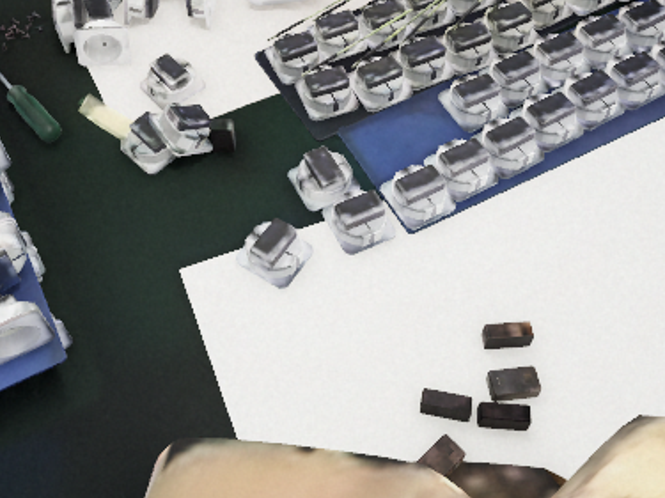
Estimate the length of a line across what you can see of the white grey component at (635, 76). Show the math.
True size: about 4.9 cm
Endpoints: (625, 55), (648, 102)
Size in pixels = sqrt((648 - 625)^2 + (102 - 55)^2) = 52 px
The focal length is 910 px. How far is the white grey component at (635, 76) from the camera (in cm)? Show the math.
Depth = focal length * true size / size in pixels = 910 * 4.9 / 52 = 85.8 cm
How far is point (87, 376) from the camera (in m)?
0.694
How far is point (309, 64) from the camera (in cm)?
85.1
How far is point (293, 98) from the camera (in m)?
0.849
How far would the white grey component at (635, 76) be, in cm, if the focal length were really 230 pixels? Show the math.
Depth = focal length * true size / size in pixels = 230 * 4.9 / 52 = 21.7 cm
